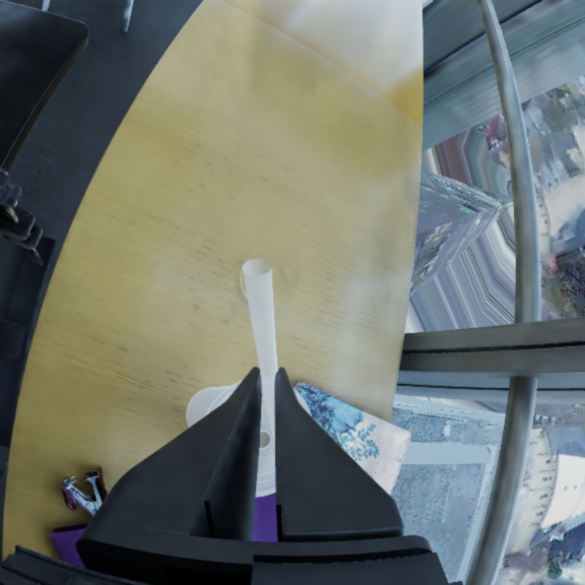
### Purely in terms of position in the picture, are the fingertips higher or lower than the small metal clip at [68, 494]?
higher

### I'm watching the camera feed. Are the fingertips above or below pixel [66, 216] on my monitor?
below

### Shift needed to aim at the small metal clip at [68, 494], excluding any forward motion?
8.0 inches left; 6.9 inches down

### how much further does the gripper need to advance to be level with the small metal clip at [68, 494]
4.1 inches

